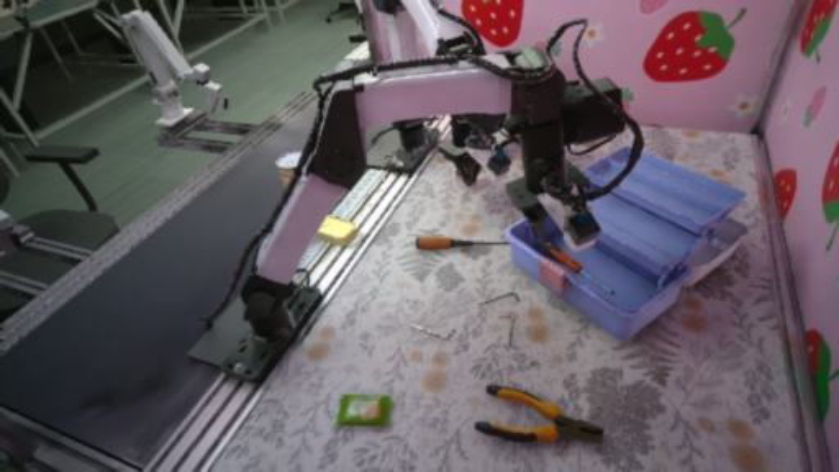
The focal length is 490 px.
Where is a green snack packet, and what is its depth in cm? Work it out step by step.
Position in the image: (354, 408)
Endpoints: (337, 409), (389, 411)
Span in the image = sqrt((389 - 337)^2 + (411 - 409)^2) = 52 px
Actual span ≈ 7.6 cm
Distance from the camera = focal length * actual span / span in the image = 490 * 7.6 / 52 = 71.6 cm
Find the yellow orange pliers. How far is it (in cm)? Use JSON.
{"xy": [548, 436], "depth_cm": 63.2}
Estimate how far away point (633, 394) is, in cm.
68.4
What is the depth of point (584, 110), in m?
0.61
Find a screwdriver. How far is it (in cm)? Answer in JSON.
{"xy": [438, 241], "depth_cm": 95.2}
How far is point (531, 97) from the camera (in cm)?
56.9
